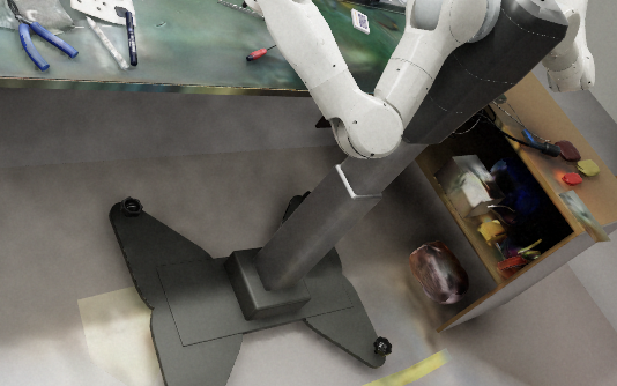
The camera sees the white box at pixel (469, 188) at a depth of 2.25 meters.
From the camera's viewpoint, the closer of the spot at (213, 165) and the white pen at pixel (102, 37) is the white pen at pixel (102, 37).
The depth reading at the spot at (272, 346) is 1.99 meters.
